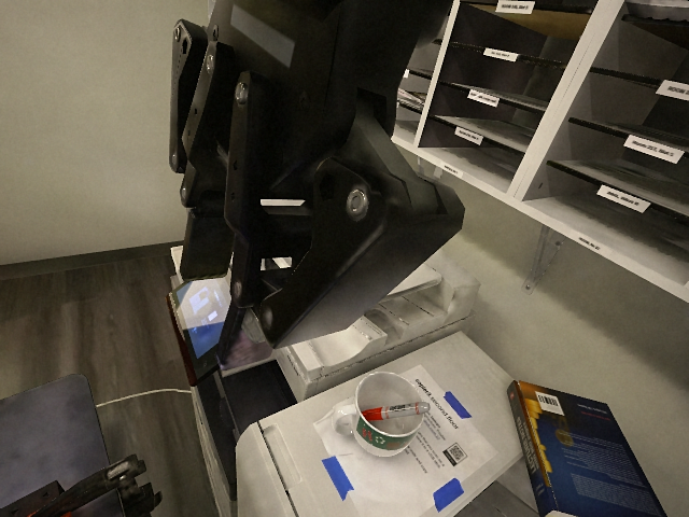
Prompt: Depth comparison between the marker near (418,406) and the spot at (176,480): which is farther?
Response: the spot at (176,480)

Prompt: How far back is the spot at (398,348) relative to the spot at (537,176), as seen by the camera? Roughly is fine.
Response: 23cm

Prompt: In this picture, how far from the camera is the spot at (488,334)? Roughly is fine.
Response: 103cm

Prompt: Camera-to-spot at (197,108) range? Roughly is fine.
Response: 11cm

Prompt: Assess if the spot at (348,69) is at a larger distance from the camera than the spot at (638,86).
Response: no

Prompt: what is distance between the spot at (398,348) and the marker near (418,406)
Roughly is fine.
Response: 22cm

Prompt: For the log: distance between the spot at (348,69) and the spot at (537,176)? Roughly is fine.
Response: 57cm

